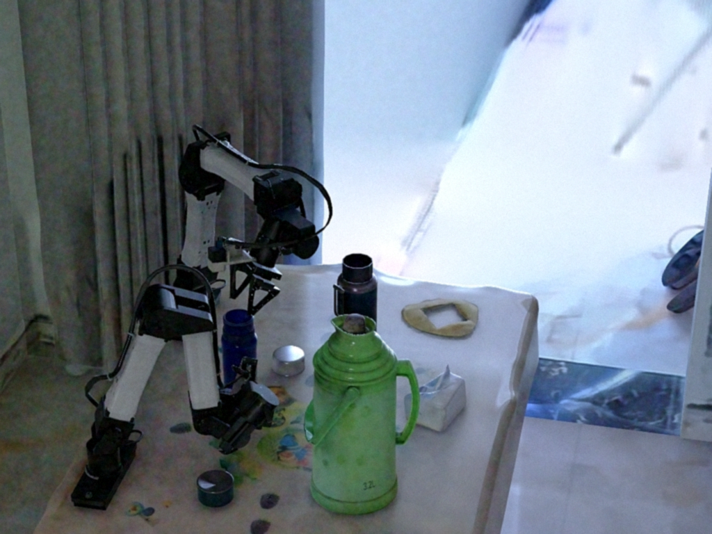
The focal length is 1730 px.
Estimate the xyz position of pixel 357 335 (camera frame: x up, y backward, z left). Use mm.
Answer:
(-124, -3115, -2)

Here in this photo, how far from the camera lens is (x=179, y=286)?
377.5cm

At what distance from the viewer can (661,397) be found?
16.387 ft

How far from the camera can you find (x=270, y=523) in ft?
10.616

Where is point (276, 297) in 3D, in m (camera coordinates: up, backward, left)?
(-0.071, -3.940, 0.182)

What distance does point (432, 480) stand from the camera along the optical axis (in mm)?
3354

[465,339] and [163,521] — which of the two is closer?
[163,521]

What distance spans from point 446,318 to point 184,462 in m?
0.763

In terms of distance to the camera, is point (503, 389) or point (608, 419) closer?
point (503, 389)

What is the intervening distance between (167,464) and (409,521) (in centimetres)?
50.2

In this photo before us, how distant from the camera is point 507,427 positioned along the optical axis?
11.568ft

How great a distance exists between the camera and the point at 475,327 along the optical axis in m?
3.839

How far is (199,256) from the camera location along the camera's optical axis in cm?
371.1

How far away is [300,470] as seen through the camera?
3.380 meters

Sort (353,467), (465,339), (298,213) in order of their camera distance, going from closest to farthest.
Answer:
(353,467)
(298,213)
(465,339)

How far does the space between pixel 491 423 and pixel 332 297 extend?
0.589m

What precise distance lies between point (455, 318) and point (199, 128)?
740 millimetres
